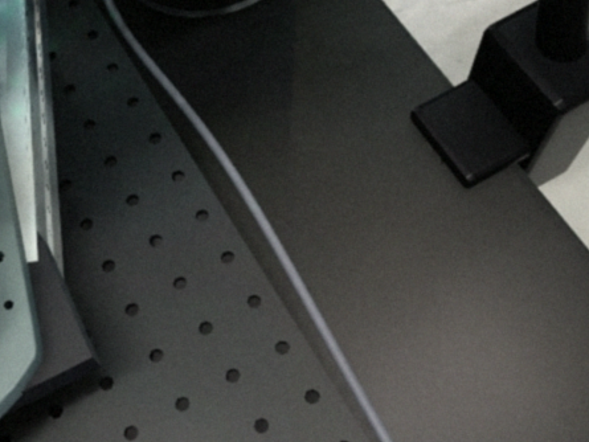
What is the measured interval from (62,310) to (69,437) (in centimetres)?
6.1

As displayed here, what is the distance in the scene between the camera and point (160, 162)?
0.372 meters

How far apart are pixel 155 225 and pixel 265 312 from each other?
6.9 centimetres

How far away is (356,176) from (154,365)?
0.138 metres

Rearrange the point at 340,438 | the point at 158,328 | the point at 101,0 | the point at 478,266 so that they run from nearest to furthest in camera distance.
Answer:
the point at 340,438 → the point at 158,328 → the point at 478,266 → the point at 101,0

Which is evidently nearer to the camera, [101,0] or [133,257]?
[133,257]

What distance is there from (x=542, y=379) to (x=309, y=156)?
152mm

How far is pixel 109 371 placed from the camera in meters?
0.327

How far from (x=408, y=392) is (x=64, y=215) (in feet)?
0.601

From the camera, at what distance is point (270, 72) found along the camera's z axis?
40.8cm

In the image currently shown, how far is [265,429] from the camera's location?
0.320 meters

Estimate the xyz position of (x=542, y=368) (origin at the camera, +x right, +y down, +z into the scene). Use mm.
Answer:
(108, 66, 339)

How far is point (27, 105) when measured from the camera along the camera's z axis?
339mm

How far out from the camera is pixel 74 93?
390mm

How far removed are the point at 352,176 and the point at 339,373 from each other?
10.1cm

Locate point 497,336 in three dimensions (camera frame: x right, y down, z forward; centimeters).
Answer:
(9.0, 5.3, 34.6)

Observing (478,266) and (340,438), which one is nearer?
(340,438)

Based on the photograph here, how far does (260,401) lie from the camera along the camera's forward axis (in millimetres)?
322

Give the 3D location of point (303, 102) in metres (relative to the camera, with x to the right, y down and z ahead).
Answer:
(0.004, -0.061, 0.399)

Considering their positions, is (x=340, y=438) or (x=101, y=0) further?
(x=101, y=0)

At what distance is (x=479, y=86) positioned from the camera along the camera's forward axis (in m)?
0.392

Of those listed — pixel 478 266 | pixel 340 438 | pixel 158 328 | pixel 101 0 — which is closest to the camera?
pixel 340 438

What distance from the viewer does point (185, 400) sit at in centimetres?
32.6
